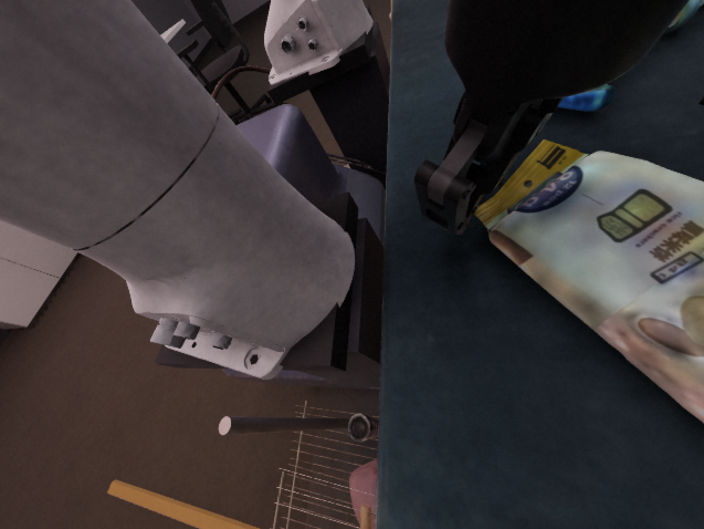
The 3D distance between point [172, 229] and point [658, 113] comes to 35.1 centimetres.
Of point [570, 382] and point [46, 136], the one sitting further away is point [570, 382].
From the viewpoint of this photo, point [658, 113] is 20.7 centimetres away.
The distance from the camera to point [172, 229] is 12.4 centimetres.
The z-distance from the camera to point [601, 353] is 15.3 centimetres.
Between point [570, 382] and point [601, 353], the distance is 2.5 centimetres.
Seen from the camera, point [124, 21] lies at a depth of 9.7 centimetres.
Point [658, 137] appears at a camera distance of 19.8 centimetres.
